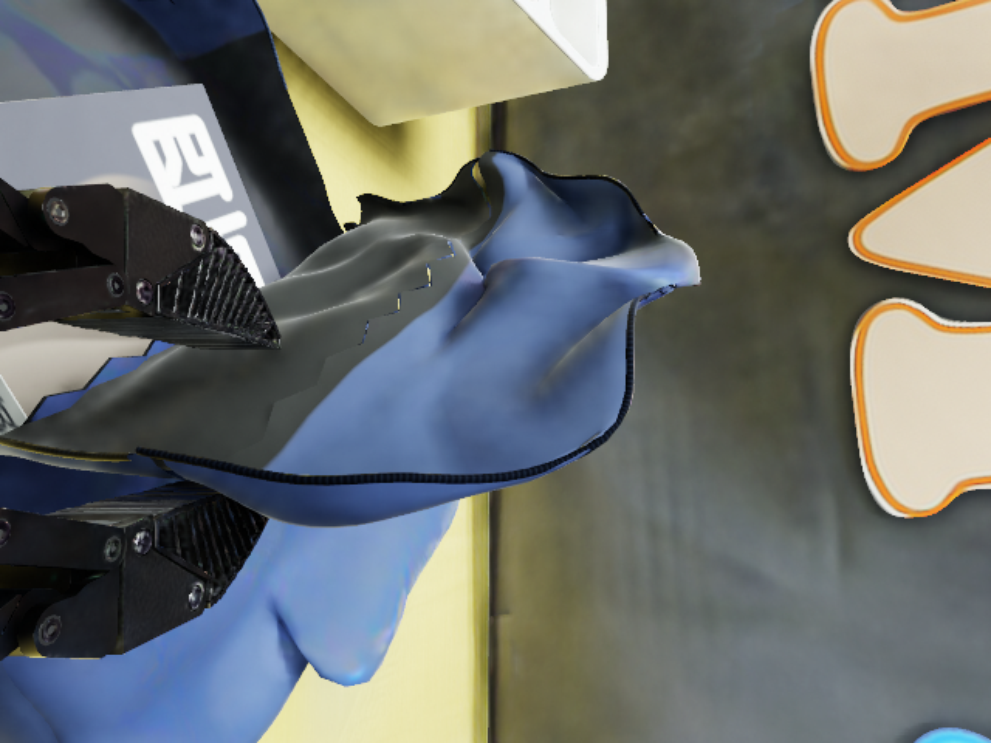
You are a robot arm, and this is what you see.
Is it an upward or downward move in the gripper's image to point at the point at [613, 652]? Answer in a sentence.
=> For pointing at the point at [613, 652], the required shift in the wrist image is down.
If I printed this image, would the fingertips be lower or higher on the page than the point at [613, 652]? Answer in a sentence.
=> The fingertips are higher in the image.
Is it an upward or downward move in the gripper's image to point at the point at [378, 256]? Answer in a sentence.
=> For pointing at the point at [378, 256], the required shift in the wrist image is up.
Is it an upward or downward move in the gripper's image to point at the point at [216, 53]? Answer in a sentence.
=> For pointing at the point at [216, 53], the required shift in the wrist image is up.
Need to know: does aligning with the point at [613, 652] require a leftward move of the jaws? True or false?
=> false
